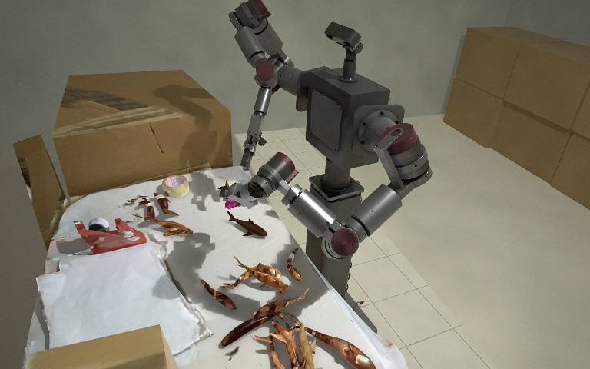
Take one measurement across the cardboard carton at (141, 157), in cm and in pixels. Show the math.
Physical size ≈ 70.3 cm
Endpoints: (61, 168), (231, 146)
Size in pixels = √((231 − 61)² + (168 − 146)²) = 171 px
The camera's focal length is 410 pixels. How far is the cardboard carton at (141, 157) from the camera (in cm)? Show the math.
Depth = focal length × physical size ÷ size in pixels = 410 × 70.3 ÷ 171 = 168.6 cm
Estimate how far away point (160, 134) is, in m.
1.732
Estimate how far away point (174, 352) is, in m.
1.058
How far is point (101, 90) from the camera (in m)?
1.915
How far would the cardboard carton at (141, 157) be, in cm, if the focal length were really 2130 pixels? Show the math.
Depth = focal length × physical size ÷ size in pixels = 2130 × 70.3 ÷ 171 = 875.7 cm
